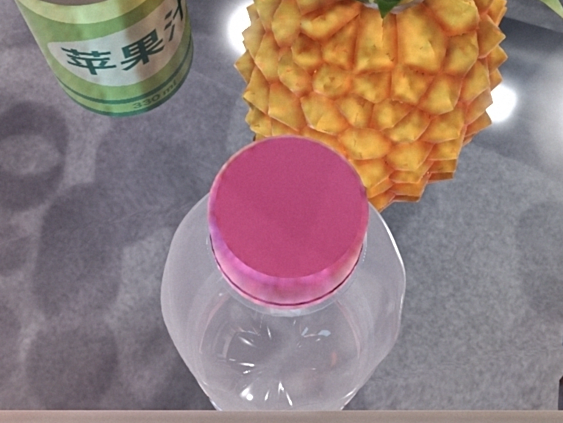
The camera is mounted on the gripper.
Operator: the spot at <487, 102> vs the water bottle at <326, 294>, which is further away
Robot: The spot at <487, 102>
Operator: Measure the straight-line distance from the spot at <253, 54> to the spot at <273, 130>. Use cm.
Robot: ~2.8 cm
Operator: What depth does the camera see the spot at <253, 54> at? Use cm.
Robot: ~31.5 cm
Operator: Report the point-to-point distance between the water bottle at <326, 294> and the spot at <487, 102>. Use cm.
Robot: ~16.5 cm
Operator: Does the camera see the spot at <59, 38> at a greater distance than the spot at <262, 140>? (Y/N)
Robot: Y
